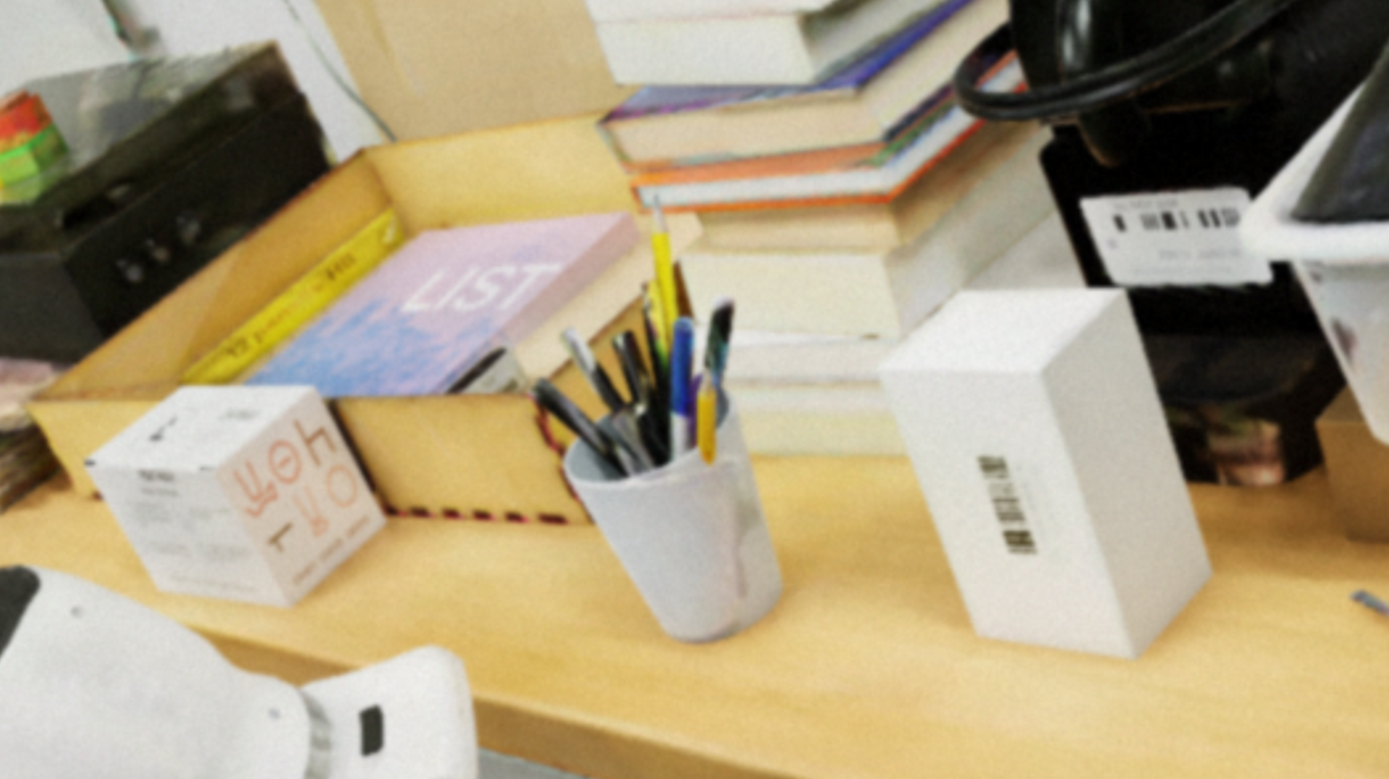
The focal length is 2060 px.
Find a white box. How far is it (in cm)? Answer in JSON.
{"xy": [1097, 484], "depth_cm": 72.9}
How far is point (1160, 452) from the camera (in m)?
0.75
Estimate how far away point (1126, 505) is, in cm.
74.0
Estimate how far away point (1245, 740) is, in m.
0.70
